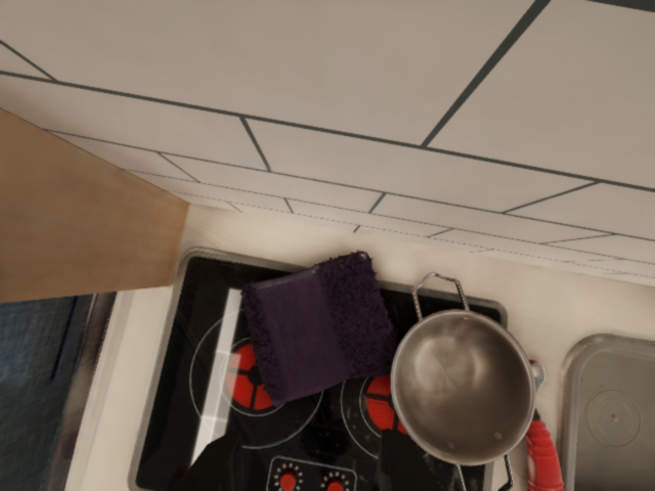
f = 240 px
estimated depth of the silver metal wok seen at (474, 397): 192 millimetres.
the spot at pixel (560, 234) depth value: 117 millimetres.
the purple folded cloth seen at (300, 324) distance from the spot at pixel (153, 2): 171 millimetres.
